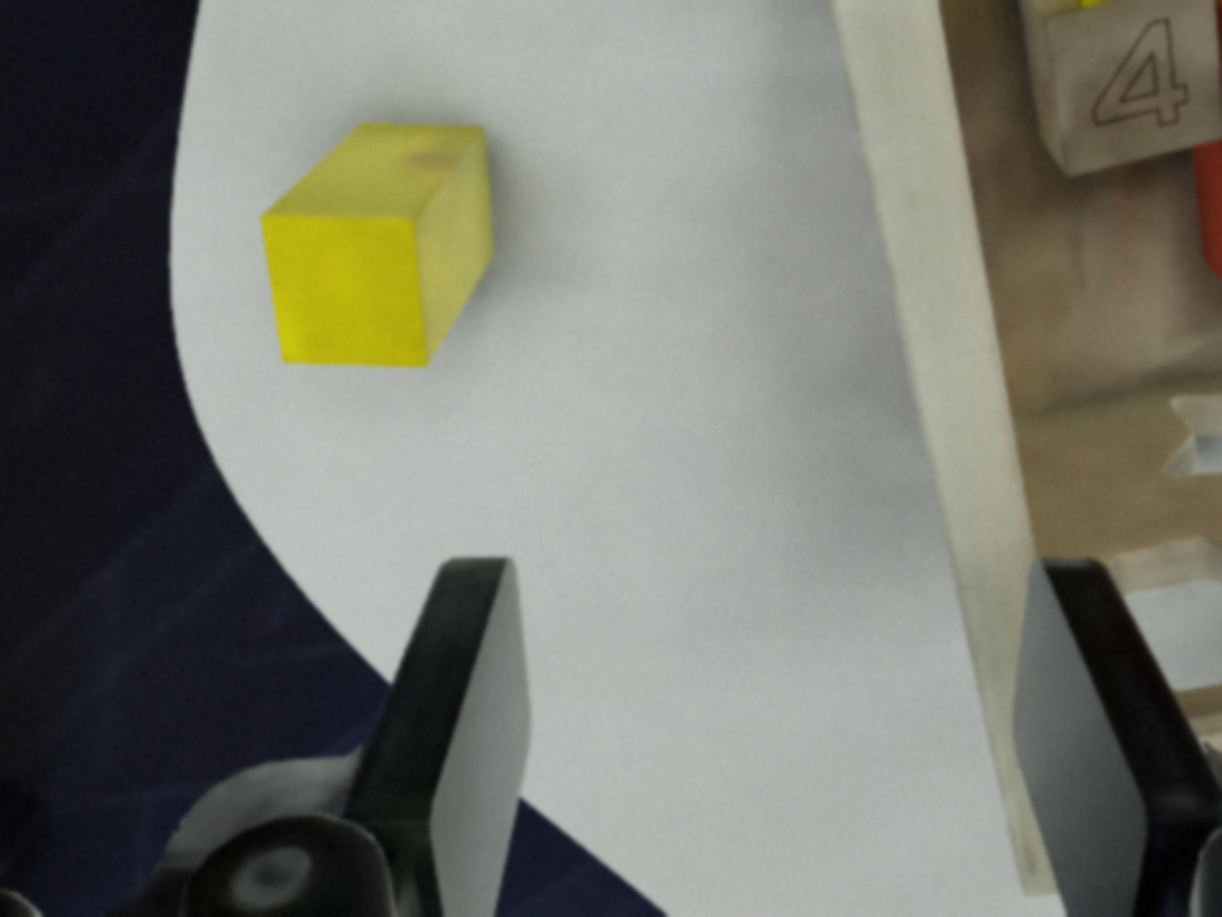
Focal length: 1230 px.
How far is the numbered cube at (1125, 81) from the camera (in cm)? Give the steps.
Actual span: about 3.4 cm
Edges: (1033, 89), (1221, 73)
Apparent span = sqrt((1221 - 1033)^2 + (89 - 73)^2) = 189 px
Depth = focal length * actual span / apparent span = 1230 * 3.4 / 189 = 22.1 cm
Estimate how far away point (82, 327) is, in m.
1.127
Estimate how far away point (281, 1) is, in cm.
26.0
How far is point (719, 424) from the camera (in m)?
0.305
